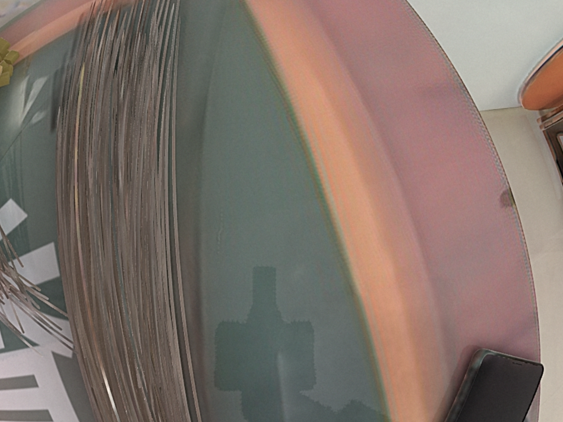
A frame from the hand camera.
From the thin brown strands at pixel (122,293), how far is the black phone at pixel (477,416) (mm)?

222 mm

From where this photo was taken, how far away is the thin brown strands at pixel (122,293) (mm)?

123 mm

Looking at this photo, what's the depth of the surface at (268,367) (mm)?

133 mm

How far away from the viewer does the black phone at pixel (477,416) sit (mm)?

123 mm

